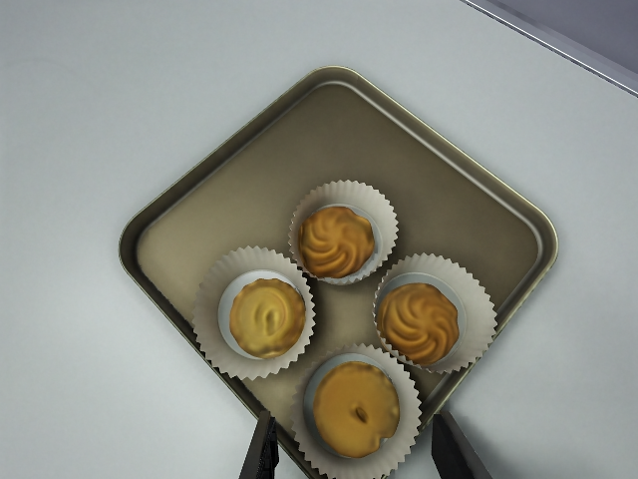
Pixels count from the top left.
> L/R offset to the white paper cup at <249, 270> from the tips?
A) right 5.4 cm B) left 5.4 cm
B
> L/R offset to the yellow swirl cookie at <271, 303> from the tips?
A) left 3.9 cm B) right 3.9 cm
A
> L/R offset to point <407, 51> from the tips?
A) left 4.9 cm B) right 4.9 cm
B
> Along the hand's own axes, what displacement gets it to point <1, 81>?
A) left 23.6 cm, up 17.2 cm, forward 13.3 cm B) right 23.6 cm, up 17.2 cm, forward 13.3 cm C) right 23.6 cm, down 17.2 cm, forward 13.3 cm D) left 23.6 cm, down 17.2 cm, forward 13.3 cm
A
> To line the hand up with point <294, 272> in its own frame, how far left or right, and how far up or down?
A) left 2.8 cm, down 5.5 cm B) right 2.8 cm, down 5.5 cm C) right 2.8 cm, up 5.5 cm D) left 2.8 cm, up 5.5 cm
D
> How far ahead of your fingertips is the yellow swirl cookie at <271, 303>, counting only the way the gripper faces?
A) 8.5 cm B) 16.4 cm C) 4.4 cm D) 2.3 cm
C
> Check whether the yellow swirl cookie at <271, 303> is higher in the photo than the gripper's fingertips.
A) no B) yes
B
